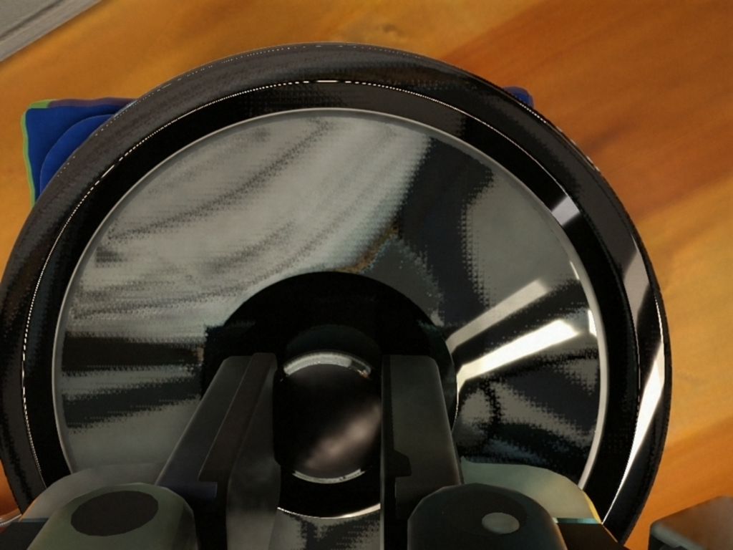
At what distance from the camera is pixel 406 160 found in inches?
4.18

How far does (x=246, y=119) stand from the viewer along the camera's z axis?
106 mm

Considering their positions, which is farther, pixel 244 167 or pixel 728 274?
pixel 728 274

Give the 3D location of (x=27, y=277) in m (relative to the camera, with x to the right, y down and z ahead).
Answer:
(-0.048, 0.000, 0.107)

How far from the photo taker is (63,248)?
0.352 ft

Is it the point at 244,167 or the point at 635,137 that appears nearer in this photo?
the point at 244,167

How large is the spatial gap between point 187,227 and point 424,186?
3.4cm

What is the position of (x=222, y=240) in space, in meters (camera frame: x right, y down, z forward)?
(-0.020, -0.005, 0.107)

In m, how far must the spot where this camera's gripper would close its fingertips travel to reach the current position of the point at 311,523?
0.02

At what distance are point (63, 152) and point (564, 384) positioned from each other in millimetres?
80

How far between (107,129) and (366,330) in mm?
45

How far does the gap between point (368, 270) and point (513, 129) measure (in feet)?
0.09

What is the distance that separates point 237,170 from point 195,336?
0.080ft

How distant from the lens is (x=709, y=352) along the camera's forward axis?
0.20m

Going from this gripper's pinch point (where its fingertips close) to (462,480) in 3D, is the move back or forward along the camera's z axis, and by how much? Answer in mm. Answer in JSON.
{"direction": "back", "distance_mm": 31}

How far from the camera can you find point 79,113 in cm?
11.2

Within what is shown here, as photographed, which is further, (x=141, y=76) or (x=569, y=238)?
(x=141, y=76)

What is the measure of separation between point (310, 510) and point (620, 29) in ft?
0.45

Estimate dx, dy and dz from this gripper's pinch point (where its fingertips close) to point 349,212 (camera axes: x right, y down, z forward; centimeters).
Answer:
(0.3, -3.1, 0.1)

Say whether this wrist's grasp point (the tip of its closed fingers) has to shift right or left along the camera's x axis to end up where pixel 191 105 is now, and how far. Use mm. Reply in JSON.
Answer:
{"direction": "left", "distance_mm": 19}

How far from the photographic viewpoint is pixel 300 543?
113mm

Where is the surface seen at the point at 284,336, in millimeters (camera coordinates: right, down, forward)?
(-12, 9, 107)

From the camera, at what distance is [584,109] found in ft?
0.61

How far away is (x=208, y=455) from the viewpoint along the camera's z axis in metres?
0.07

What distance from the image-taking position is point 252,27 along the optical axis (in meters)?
0.18
